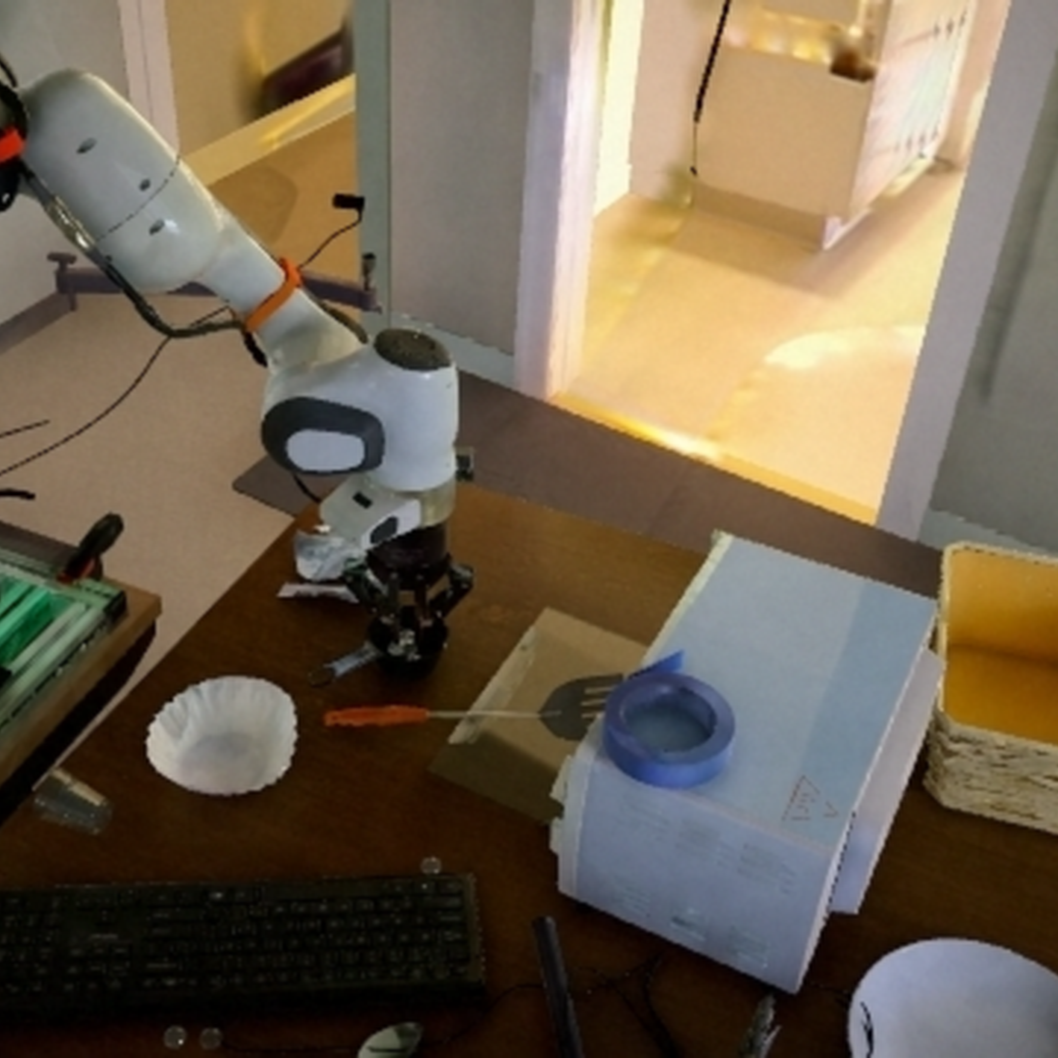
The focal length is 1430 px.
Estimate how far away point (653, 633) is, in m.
1.603
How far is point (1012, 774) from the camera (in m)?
1.343
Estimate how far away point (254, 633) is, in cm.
159.1
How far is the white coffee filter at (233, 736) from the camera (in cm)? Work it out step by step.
Real span ≈ 14.4 cm
Edges: (150, 736), (296, 736)
Span in pixels = 296 − 150 = 146 px
Distance = focal length × real span / span in pixels = 1430 × 14.4 / 146 = 141.0 cm
